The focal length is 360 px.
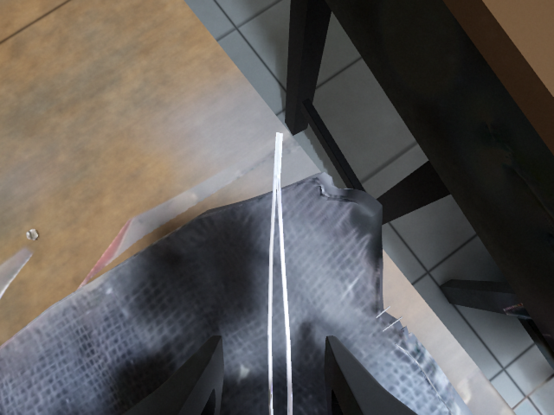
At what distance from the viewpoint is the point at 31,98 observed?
0.205 meters

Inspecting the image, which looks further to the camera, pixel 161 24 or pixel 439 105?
pixel 439 105

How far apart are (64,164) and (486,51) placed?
0.864 ft

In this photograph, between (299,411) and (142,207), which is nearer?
(299,411)

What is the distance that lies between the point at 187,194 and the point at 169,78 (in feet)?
0.228

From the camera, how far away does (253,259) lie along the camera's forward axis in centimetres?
14.6

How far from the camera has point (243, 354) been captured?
0.142 metres

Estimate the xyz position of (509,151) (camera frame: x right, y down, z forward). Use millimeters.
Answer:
(186, -45, 290)

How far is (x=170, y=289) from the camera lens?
0.147 m

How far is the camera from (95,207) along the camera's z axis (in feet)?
0.635

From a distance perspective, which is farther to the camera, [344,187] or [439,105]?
[344,187]

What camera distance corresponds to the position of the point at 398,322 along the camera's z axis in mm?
150

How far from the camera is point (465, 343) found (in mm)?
980

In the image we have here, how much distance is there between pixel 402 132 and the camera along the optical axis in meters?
1.086

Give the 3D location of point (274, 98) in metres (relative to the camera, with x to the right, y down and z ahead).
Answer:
(-0.007, -0.332, 1.106)

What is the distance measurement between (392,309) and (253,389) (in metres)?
0.083

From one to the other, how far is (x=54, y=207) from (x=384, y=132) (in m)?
1.022

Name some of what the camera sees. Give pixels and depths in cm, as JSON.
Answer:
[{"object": "silver tweezers", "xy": [277, 163], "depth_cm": 14.5}]
